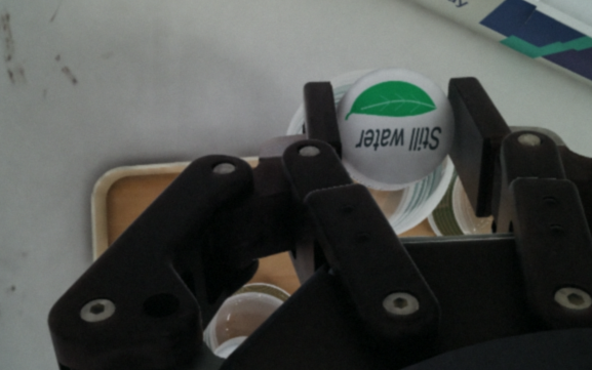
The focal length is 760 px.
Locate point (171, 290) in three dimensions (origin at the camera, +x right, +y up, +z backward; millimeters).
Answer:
(-20, -17, -124)

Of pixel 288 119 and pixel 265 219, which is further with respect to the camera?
pixel 288 119

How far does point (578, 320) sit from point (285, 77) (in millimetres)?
425

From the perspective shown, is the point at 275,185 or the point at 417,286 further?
the point at 275,185

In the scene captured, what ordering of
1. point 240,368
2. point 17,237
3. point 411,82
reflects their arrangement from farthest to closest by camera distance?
point 17,237 > point 411,82 > point 240,368

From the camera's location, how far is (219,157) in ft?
0.531

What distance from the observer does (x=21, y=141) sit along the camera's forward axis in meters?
0.518

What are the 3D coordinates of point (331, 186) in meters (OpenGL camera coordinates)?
(0.007, 0.000, -0.151)

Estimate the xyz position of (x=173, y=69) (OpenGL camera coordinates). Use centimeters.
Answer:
(-8.4, 8.0, -52.2)

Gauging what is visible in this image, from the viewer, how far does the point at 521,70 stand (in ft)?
1.715

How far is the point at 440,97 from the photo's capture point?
0.197m

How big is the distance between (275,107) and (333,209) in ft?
1.276

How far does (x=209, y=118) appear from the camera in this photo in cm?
52.0

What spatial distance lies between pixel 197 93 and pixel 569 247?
419mm

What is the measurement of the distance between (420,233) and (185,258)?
1.264 feet

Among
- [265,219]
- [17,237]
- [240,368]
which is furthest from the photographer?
[17,237]

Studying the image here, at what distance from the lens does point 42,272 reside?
51.2 centimetres

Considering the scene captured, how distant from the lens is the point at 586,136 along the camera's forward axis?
1.706 feet

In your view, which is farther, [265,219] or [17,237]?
[17,237]

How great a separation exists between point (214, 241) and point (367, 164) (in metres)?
0.052

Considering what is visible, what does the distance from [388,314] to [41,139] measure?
1.478ft

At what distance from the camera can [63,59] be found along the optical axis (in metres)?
0.522

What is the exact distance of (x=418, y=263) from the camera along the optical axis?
0.435ft
